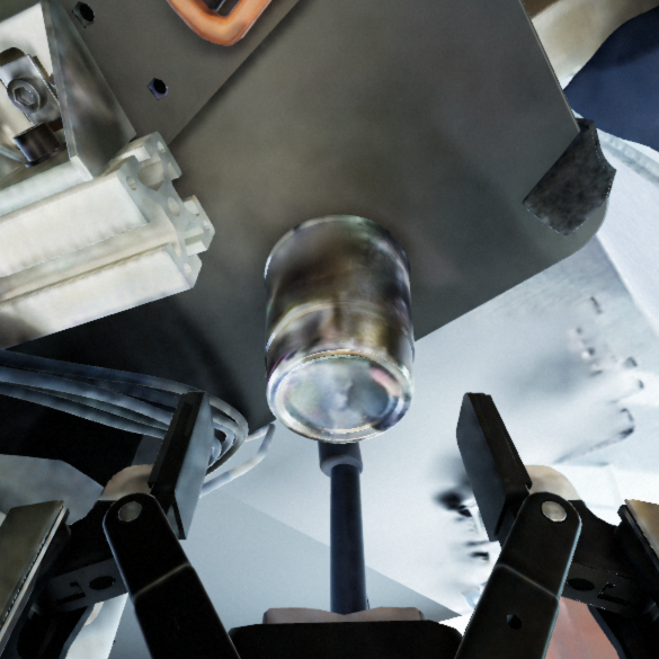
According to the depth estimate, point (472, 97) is 15.4cm from the camera.
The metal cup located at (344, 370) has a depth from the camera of 14.0cm.
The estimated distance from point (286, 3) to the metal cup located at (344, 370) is 10.7cm.
